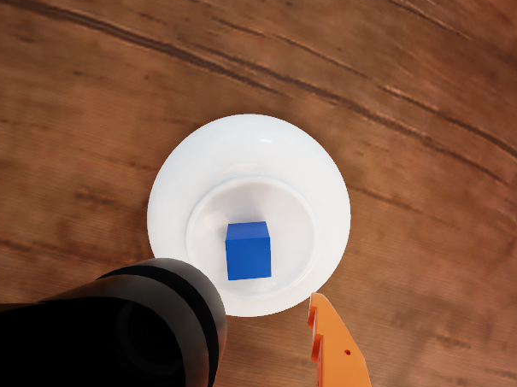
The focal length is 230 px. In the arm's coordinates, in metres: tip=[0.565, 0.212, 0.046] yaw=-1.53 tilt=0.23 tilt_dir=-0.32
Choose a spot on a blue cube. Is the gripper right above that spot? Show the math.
Blue cube: pixel (243, 249)
Going straight down, the gripper lands at: (256, 277)
Offset right in the picture: about -0.005 m
Offset up in the picture: about 0.014 m
Picture right, in the arm's axes = (cos(yaw), sin(yaw)) = (cos(-1.53), sin(-1.53)) = (0.041, -0.999)
Picture up, in the arm's axes = (-sin(yaw), cos(yaw)) = (0.999, 0.041)
Move = offset right * picture right + offset up * picture up = -0.005 * (0.041, -0.999) + 0.014 * (0.999, 0.041) = (0.014, 0.006) m
Target = tip + move = (0.565, 0.212) + (0.014, 0.006) = (0.579, 0.218) m
Distance to move = sqrt(0.014^2 + 0.006^2) = 0.015 m
Lined up (within 0.02 m)? 0.015 < 0.02, so yes
